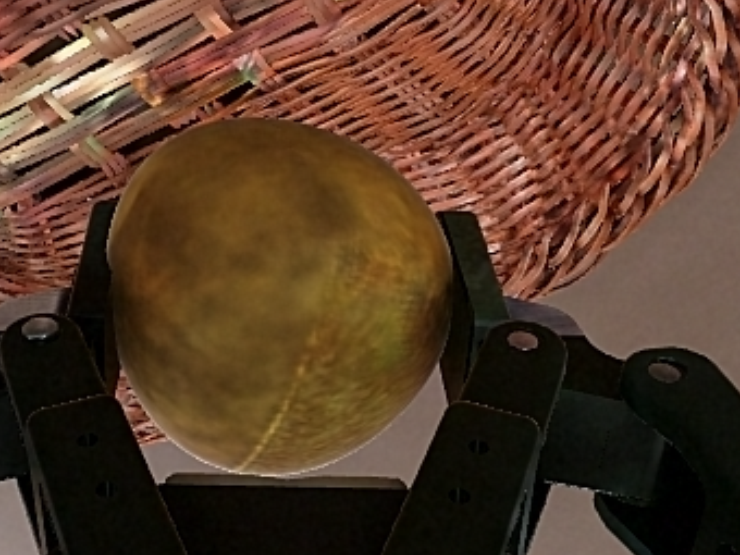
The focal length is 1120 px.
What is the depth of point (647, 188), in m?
0.355
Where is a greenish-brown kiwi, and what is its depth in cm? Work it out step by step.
Pixel: (244, 316)
Opposite edges: (113, 297), (452, 297)
Span in the image = 452 - 113 = 339 px
Physical span ≈ 5.4 cm
Distance = focal length · physical span / span in the image = 1120 · 5.4 / 339 = 17.8 cm
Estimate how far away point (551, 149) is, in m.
0.382
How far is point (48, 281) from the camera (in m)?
0.440
